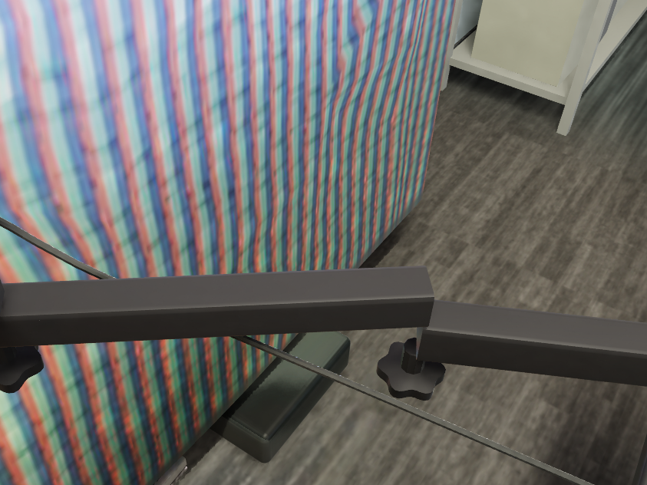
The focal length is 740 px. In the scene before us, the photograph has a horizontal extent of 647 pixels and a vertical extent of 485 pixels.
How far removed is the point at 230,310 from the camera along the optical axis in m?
0.367

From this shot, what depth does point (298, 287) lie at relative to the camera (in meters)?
0.376

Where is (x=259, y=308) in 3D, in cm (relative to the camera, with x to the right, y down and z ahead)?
(-3.2, 3.3, 36.8)

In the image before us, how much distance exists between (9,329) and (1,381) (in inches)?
1.49

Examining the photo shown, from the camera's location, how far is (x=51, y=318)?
358mm

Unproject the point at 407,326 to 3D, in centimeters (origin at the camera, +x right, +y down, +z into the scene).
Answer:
(4.4, 4.4, 38.9)

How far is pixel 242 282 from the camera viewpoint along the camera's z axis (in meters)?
0.376

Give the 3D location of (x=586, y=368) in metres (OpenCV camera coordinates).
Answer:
(0.141, 0.067, 0.401)

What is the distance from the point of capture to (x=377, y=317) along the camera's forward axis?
1.252ft

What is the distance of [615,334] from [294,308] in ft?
0.565

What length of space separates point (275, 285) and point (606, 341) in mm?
177

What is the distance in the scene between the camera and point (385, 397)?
41.2cm

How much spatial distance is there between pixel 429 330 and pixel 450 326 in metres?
0.012

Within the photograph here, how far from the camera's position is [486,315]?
1.320ft

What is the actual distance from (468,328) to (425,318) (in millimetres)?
26

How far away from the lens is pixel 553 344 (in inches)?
15.40

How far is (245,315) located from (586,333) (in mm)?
181

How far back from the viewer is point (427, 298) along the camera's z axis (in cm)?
37.6

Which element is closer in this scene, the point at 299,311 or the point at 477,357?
the point at 299,311

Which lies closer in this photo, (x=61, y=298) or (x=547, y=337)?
(x=61, y=298)

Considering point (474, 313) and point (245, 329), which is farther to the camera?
point (474, 313)
